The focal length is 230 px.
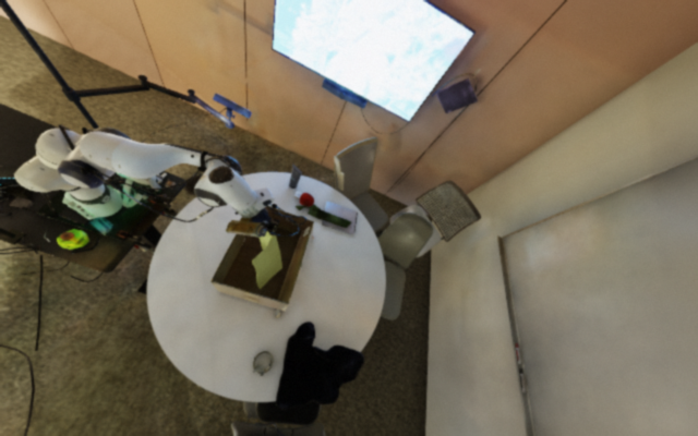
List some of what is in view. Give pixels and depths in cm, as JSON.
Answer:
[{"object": "yellow towel", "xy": [265, 263], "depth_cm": 101.8}, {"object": "black jacket", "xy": [308, 377], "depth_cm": 113.0}]

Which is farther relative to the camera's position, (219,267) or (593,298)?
(593,298)

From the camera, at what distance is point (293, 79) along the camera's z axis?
1.99 metres

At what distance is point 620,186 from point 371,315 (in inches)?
64.14

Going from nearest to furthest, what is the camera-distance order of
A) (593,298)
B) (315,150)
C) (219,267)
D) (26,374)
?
(219,267) → (593,298) → (26,374) → (315,150)

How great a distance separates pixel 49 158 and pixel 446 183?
2336 mm

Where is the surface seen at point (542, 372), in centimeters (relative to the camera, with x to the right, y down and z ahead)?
(112.0, 89.3, 134.2)

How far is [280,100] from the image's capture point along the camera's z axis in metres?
2.20

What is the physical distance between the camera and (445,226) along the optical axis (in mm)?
2322

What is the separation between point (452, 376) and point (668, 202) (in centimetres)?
173.8

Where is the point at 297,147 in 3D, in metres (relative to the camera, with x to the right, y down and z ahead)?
(-0.593, -0.805, 2.654)

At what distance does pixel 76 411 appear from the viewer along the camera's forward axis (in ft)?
4.48

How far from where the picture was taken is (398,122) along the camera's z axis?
2074 millimetres

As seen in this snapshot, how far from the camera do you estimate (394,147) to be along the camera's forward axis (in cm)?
230.9

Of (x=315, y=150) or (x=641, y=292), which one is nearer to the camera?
(x=641, y=292)

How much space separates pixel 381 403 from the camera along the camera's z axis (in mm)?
1931

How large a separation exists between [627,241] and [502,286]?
755 mm

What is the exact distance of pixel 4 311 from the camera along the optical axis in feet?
4.70
